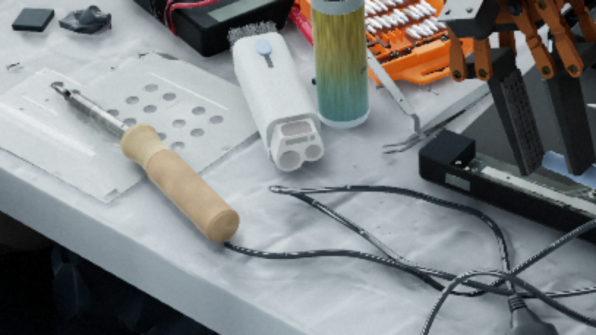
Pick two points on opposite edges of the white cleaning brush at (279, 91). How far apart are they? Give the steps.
Actual span ≈ 3.9 cm
Endpoints: (249, 104), (302, 83)
Span in the image = √((302 − 249)² + (104 − 83)²) = 57 px
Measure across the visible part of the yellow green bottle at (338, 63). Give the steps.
Actual span ≈ 3.5 cm
Endpoints: (315, 65), (367, 62)
Span in the image = √((367 − 315)² + (65 − 62)²) = 52 px
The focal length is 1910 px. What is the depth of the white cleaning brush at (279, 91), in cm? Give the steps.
Depth = focal length × actual span ÷ span in the image = 1910 × 3.9 ÷ 57 = 130.7 cm
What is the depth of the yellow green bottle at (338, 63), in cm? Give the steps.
Depth = focal length × actual span ÷ span in the image = 1910 × 3.5 ÷ 52 = 128.6 cm
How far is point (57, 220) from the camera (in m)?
1.271
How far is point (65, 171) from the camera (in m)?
1.277
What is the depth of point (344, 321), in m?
1.149
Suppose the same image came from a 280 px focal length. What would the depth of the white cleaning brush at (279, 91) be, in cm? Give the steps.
Depth = focal length × actual span ÷ span in the image = 280 × 3.9 ÷ 57 = 19.2 cm
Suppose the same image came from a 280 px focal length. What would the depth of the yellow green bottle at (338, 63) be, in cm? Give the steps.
Depth = focal length × actual span ÷ span in the image = 280 × 3.5 ÷ 52 = 18.8 cm
